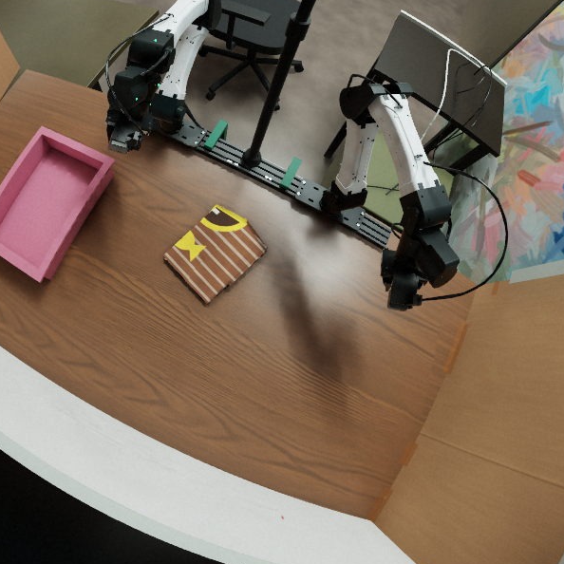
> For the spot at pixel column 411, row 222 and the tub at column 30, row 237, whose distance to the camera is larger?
Of the pair the spot at pixel column 411, row 222 and the tub at column 30, row 237, the one farther out is the tub at column 30, row 237.
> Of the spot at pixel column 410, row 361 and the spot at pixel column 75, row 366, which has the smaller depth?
Looking at the spot at pixel column 410, row 361 and the spot at pixel column 75, row 366, what sits nearer the lens is the spot at pixel column 75, row 366.
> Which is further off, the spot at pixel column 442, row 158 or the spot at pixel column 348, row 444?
Measured from the camera, the farther of the spot at pixel column 442, row 158 and the spot at pixel column 348, row 444 is the spot at pixel column 442, row 158.
